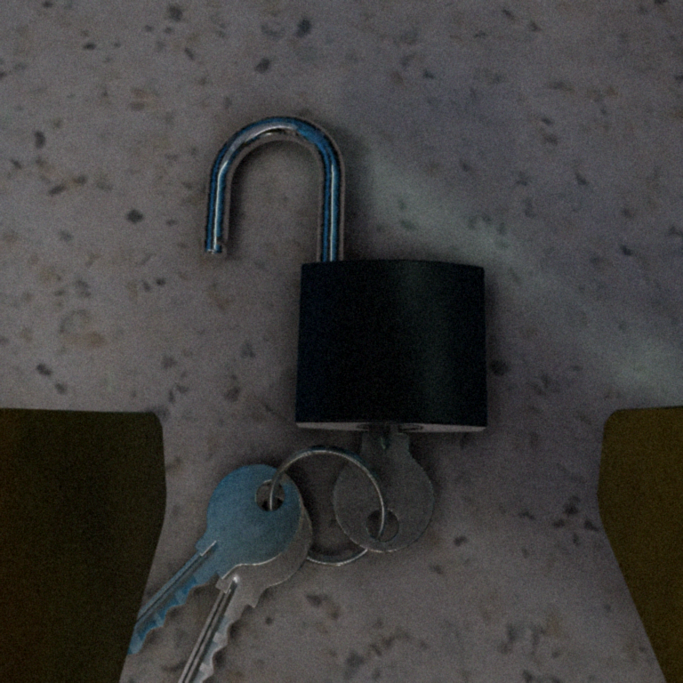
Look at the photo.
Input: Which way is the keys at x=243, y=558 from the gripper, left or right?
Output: Hmm, left.
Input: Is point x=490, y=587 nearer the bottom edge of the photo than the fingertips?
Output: Yes.
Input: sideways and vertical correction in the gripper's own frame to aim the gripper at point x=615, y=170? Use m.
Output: Shift 0.049 metres right and 0.036 metres up.
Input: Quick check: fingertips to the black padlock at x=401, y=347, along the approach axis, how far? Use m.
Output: 0.028 metres or so.
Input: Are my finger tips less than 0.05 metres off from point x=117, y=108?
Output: No
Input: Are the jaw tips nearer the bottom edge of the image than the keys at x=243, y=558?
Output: No.
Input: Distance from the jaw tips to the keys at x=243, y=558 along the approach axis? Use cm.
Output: 2.0 centimetres from the fingertips.
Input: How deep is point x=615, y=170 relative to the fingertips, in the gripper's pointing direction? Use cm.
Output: Close to 5.8 centimetres.
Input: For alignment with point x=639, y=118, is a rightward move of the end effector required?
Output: Yes
